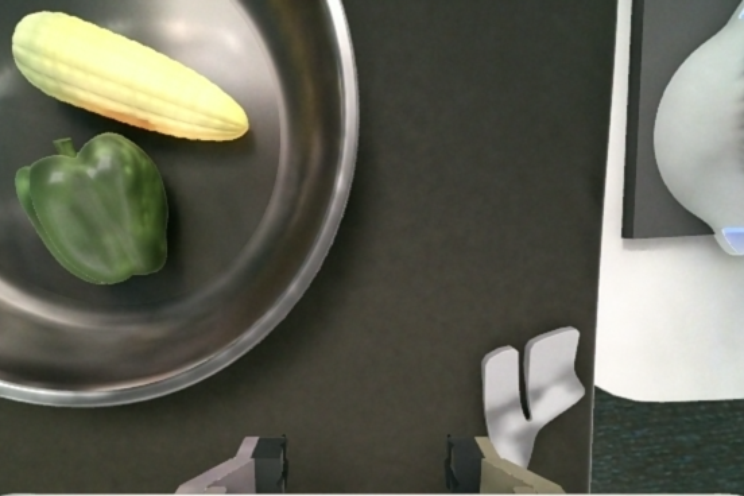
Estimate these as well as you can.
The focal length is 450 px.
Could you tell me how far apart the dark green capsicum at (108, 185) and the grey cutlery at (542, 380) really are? Measured point to point, the dark green capsicum at (108, 185) and the grey cutlery at (542, 380) are 8.3 inches apart.
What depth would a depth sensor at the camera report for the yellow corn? The z-distance from the camera to the yellow corn is 6.9 inches.
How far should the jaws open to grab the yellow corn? The width of the yellow corn is 1.2 inches.
